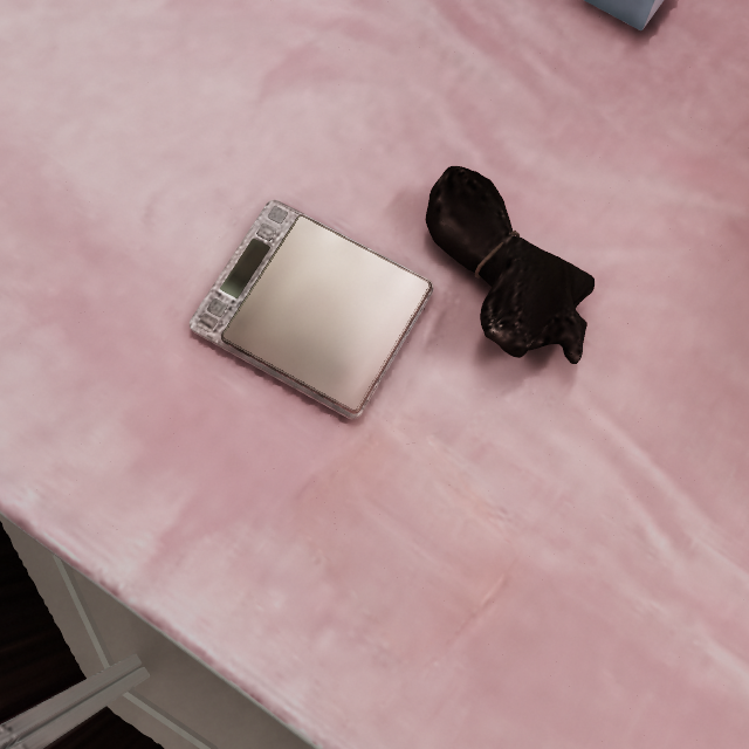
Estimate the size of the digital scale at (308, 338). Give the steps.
Physical span ≈ 12.7 cm
Opposite edges: (229, 260), (396, 353)
Span in the image = sqrt((396 - 229)^2 + (353 - 260)^2) = 191 px
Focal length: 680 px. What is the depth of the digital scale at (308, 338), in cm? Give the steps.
Distance = focal length * physical span / span in the image = 680 * 12.7 / 191 = 45.2 cm
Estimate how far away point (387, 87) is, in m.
0.486
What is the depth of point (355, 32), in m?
0.495
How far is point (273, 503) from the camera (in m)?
0.428
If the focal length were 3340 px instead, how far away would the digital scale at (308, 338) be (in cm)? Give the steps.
Distance = focal length * physical span / span in the image = 3340 * 12.7 / 191 = 222.1 cm
